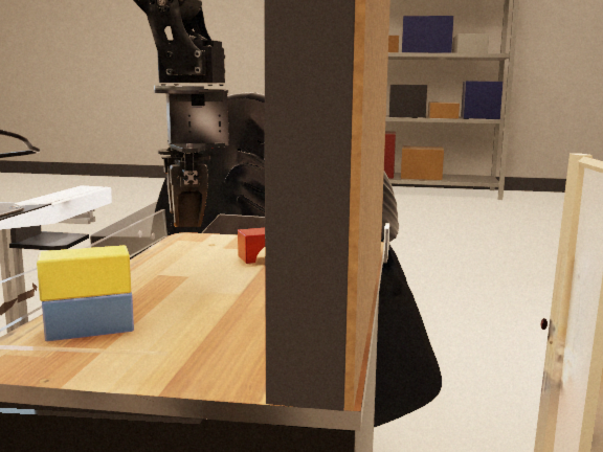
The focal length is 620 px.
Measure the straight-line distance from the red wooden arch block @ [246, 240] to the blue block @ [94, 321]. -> 20.5 centimeters.
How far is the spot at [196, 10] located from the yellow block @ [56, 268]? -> 22.8 centimeters.
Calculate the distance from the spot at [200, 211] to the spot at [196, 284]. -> 9.3 centimeters.
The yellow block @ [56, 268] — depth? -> 42.2 centimeters.
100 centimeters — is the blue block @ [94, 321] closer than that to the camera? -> Yes.
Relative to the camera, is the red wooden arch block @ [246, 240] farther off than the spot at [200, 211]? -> Yes.
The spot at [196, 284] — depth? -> 56.0 centimeters.
